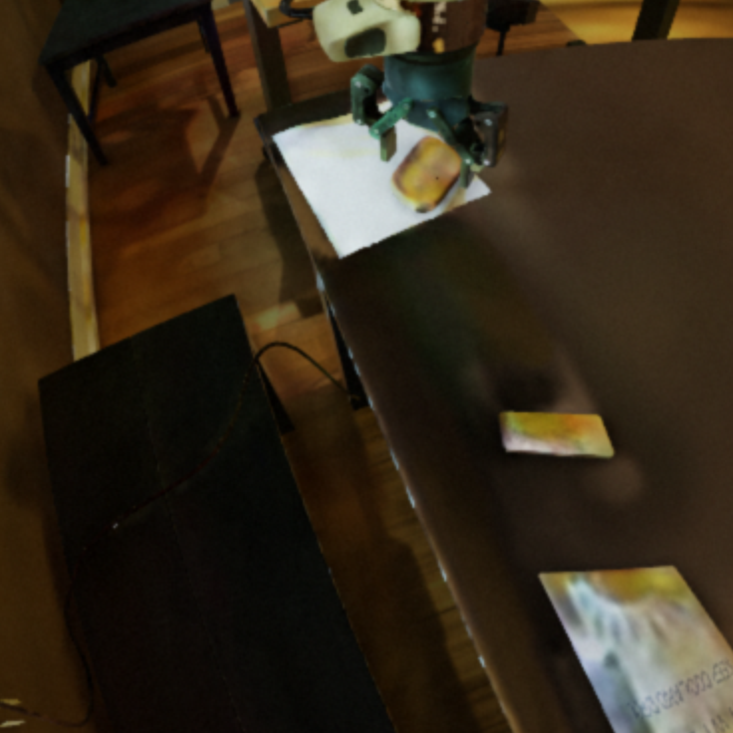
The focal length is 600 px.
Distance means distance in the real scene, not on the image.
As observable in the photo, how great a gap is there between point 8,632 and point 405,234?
725 millimetres

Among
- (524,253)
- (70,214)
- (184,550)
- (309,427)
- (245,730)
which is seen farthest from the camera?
(70,214)

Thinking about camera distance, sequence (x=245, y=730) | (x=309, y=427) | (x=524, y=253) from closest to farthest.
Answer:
1. (x=524, y=253)
2. (x=245, y=730)
3. (x=309, y=427)

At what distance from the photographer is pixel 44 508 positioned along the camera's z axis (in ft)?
3.013

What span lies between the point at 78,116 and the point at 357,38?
1.532 m

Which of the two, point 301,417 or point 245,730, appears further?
point 301,417

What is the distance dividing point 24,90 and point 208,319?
1.117 metres

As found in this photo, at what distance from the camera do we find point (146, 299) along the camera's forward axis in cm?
146.9

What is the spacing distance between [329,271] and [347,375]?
0.597 metres

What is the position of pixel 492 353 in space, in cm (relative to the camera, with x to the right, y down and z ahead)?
(10.5, -1.2, 48.8)

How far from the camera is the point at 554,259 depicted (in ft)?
1.734

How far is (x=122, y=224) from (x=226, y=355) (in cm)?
99.8

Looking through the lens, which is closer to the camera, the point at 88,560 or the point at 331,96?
the point at 331,96

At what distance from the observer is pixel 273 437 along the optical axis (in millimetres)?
781

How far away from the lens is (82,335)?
4.520 ft

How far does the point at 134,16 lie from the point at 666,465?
5.392 ft

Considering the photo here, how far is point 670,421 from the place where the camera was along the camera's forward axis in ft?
1.470

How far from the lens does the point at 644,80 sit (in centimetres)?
65.7

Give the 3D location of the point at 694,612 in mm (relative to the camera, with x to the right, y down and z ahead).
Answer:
(239, 178, 362)

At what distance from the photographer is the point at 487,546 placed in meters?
0.417

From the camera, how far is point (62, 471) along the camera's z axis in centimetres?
78.6

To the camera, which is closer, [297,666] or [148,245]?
[297,666]

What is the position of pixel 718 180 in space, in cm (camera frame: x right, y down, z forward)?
(38.8, -22.4, 57.1)
